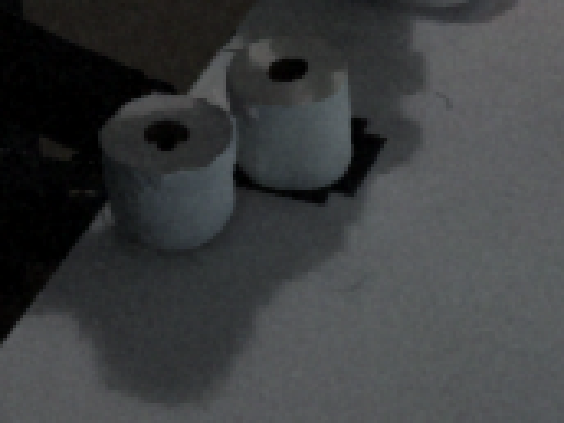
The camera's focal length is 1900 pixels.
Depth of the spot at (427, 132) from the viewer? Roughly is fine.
I'd estimate 2.0 m.
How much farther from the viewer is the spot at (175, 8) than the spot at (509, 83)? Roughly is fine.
Looks like 1.5 m.
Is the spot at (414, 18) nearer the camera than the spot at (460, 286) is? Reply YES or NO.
NO
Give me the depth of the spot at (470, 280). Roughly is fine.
About 1.9 m.
